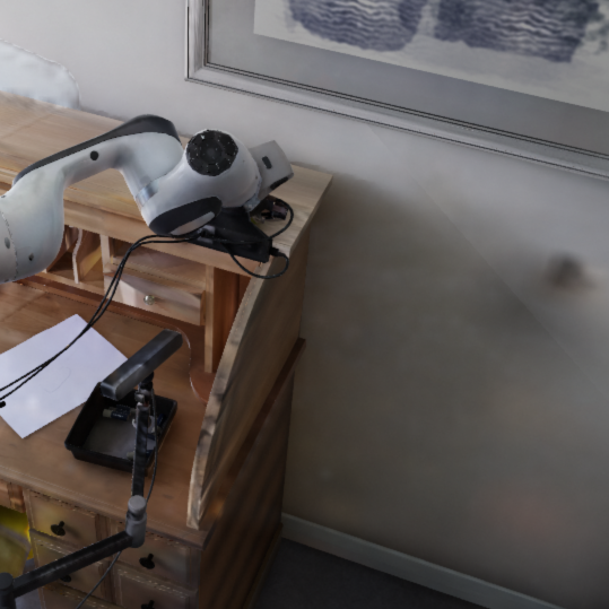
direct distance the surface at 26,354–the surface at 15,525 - 1.2ft.
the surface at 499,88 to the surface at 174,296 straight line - 2.3ft.
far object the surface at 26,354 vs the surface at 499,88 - The surface at 26,354.
